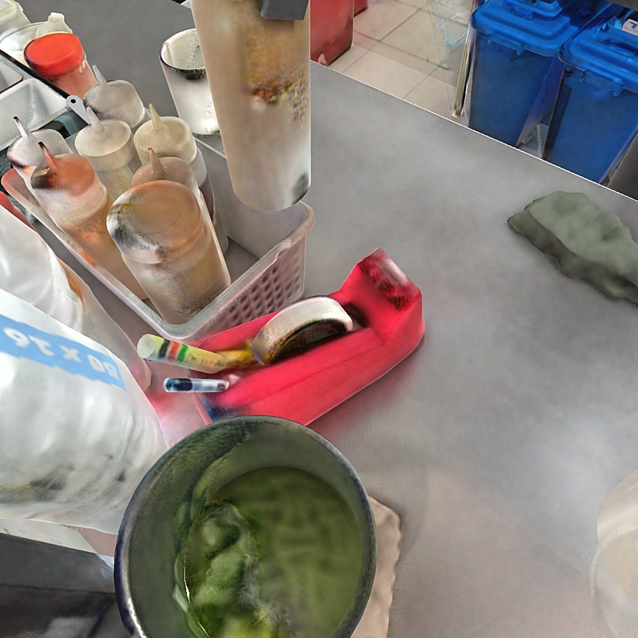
[INFO] the bottle at (x=175, y=241) distance to camera (centimetres): 34.5
[INFO] line length point (x=276, y=135) to point (x=237, y=97) (centimetres): 3.3
[INFO] the bottle at (x=175, y=241)–point (x=628, y=183) distance (centimetres): 72.2
